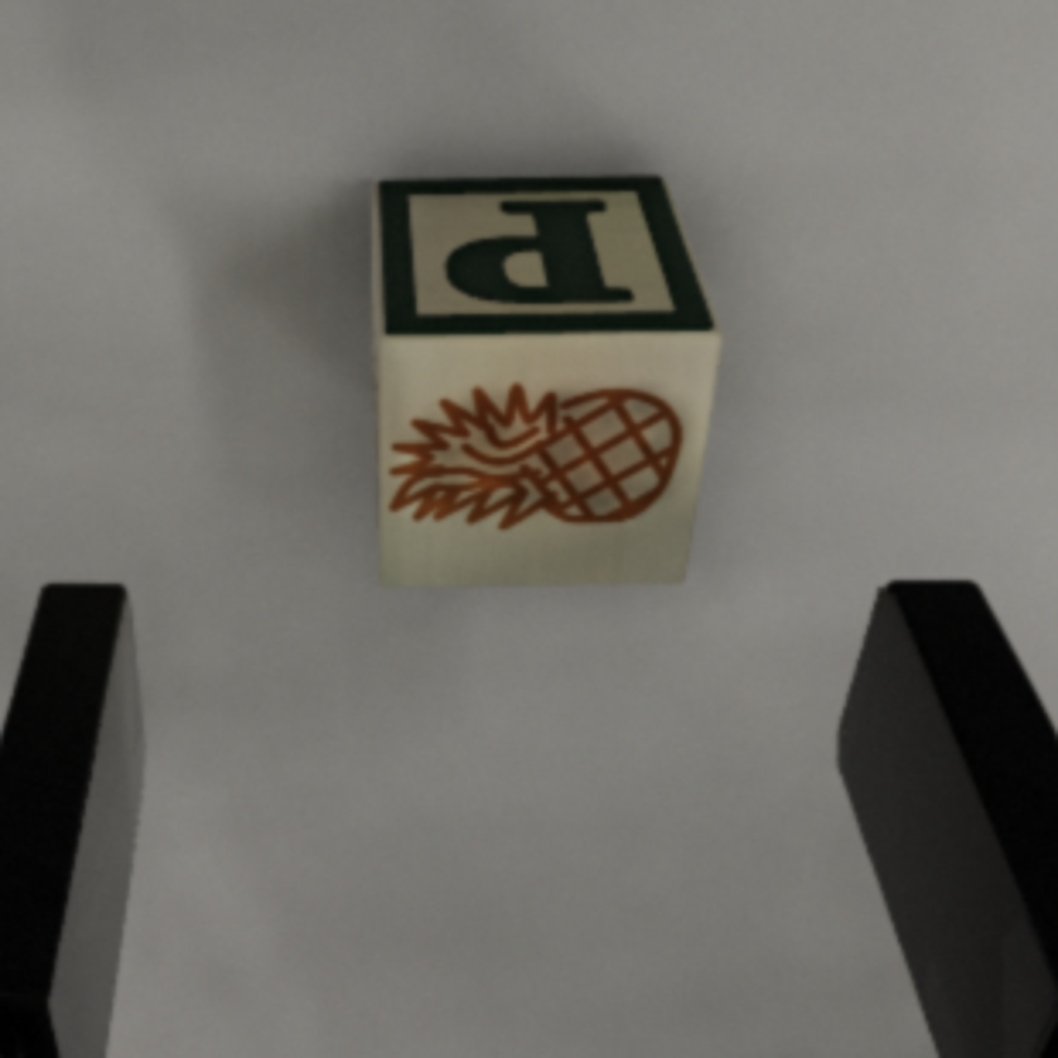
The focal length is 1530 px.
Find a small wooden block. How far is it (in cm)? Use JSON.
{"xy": [493, 295], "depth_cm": 13.5}
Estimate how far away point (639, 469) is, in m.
0.138
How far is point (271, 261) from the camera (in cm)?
16.1
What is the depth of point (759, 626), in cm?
19.1
